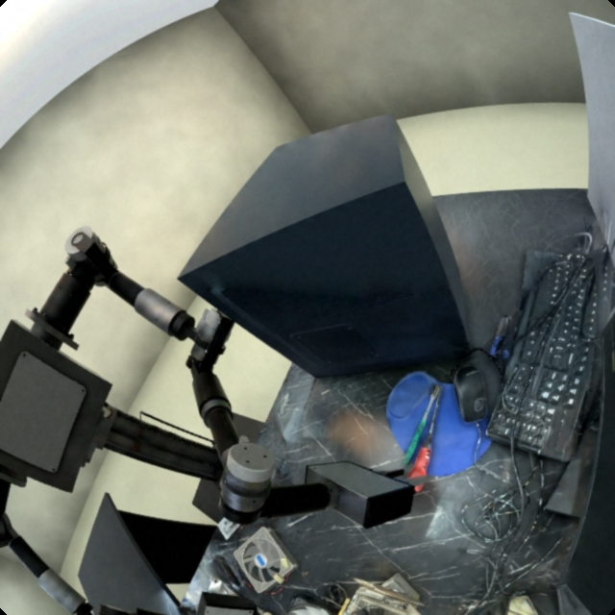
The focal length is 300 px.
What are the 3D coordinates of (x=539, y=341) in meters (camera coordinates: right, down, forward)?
(0.442, 0.065, 0.441)

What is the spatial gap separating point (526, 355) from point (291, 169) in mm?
539

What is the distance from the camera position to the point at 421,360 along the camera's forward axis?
0.579 meters

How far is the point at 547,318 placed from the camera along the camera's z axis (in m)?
0.452

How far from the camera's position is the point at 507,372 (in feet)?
1.489

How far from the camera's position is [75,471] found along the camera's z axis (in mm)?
451

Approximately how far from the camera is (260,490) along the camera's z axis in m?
0.272

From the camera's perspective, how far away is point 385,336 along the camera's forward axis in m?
0.517

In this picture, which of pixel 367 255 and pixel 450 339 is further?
pixel 450 339

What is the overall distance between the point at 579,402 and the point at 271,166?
0.717 meters

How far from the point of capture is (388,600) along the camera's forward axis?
301 millimetres

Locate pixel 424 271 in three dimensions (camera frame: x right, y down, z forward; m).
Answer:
(0.154, -0.048, 0.370)

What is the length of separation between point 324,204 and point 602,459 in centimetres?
50.3

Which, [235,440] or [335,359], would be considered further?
[335,359]

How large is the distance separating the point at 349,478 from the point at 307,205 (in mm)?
371

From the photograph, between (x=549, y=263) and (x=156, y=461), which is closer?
(x=549, y=263)

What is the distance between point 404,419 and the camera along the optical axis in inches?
21.24
